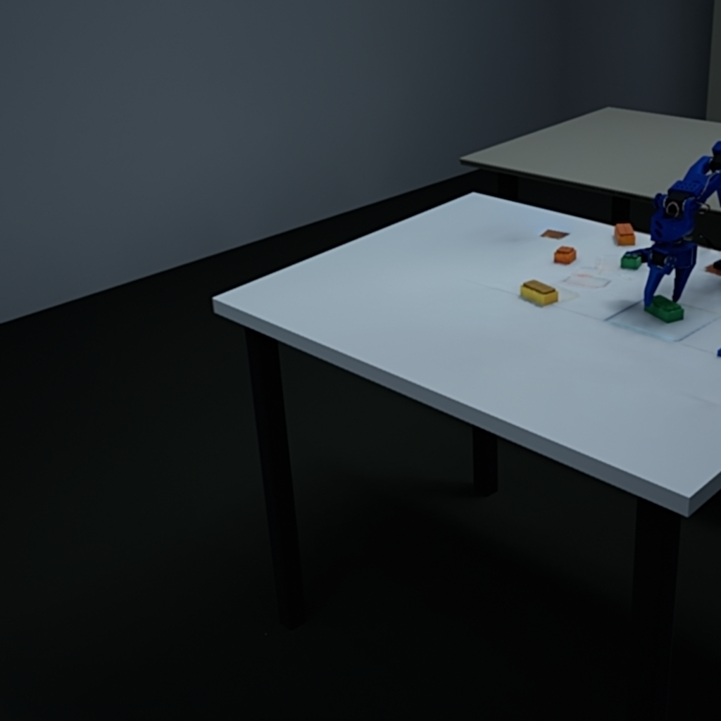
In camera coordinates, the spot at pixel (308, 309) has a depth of 1.94 metres.
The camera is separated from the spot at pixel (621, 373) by 1.65 metres.
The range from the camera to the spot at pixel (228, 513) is 2.70 metres.
